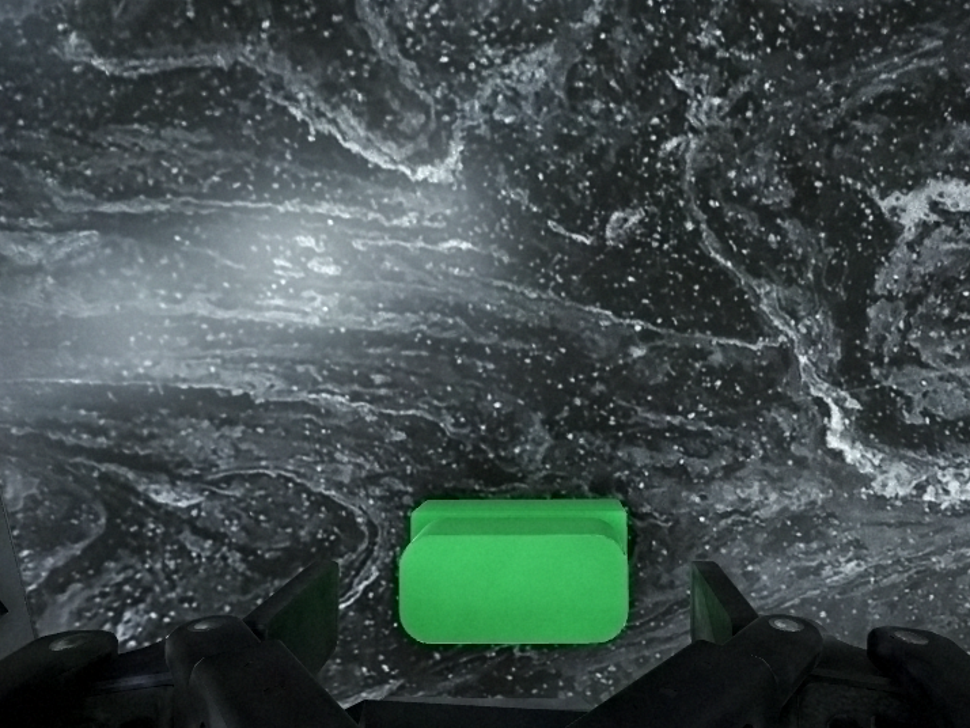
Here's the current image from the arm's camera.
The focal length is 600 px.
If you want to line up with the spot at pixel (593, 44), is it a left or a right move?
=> right
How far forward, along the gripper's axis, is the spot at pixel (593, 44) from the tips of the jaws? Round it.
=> roughly 3 cm
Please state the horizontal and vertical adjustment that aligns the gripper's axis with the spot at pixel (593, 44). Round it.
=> right: 2 cm / up: 17 cm
